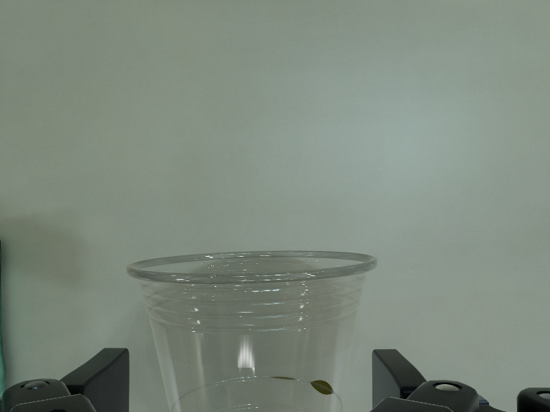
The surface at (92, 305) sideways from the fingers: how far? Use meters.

0.080 meters left

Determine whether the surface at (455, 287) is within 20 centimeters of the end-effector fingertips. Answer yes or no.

Yes

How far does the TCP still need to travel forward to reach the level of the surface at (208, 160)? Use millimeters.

About 99 millimeters

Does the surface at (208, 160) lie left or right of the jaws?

Left

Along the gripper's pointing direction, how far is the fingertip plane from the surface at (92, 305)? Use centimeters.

About 8.3 centimeters

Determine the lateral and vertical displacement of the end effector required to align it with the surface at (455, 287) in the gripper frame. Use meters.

0.092 meters right, 0.018 meters up

